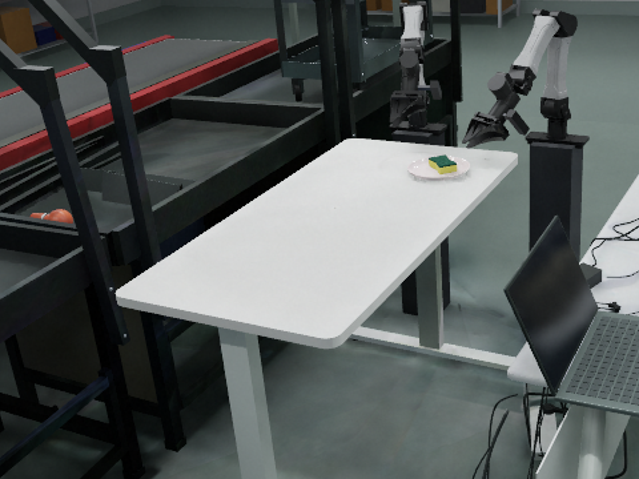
The plate at (422, 172) appears at a camera distance of 2.74 m.
Between point (181, 149) and point (175, 385), the object deeper in the scene is point (181, 149).
Out of point (517, 228) and point (341, 282), closest to the camera is point (341, 282).
The estimated depth of point (139, 257) from the camera is 2.61 m.
The camera's distance to point (451, 132) comes out to 4.49 m.
Point (269, 218) appears at a camera distance of 2.52 m.
